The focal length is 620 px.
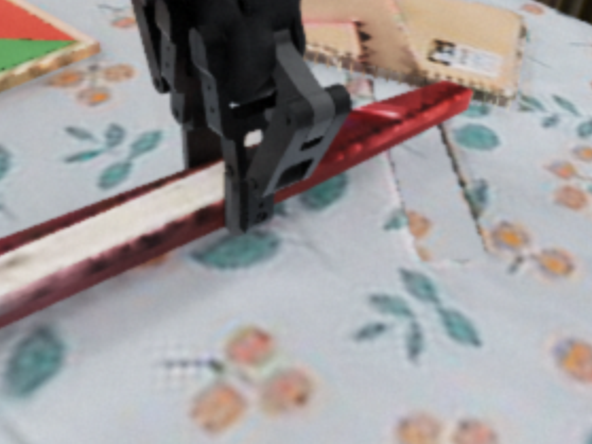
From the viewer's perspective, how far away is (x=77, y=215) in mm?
286

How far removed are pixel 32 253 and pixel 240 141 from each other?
9.4 cm

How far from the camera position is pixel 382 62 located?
1.469 feet

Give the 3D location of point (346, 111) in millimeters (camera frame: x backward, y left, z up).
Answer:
(-220, -19, 40)

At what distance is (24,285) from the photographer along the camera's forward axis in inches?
10.16

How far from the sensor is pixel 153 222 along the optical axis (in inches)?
11.16

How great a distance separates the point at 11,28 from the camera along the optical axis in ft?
1.461

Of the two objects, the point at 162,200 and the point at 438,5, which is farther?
the point at 438,5

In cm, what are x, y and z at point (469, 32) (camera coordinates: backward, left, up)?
(-49.1, -14.4, 15.7)

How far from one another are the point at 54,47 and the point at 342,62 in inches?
7.64

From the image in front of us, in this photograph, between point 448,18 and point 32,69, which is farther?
point 448,18

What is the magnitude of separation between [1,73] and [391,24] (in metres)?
0.279

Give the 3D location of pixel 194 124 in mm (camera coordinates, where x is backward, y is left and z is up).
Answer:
(-297, 46, 46)

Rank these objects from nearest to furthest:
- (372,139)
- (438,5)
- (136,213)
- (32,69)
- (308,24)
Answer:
(136,213) < (372,139) < (32,69) < (308,24) < (438,5)

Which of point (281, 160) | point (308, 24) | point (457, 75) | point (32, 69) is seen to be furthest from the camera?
point (308, 24)

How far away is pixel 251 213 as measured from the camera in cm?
28.6

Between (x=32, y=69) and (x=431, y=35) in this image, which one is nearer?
(x=32, y=69)

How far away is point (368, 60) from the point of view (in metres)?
0.448

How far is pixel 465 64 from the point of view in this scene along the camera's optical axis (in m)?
0.455

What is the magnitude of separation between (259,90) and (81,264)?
101 millimetres

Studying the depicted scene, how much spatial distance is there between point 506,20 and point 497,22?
11 millimetres

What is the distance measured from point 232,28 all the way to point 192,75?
0.186ft

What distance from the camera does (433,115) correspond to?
362 mm
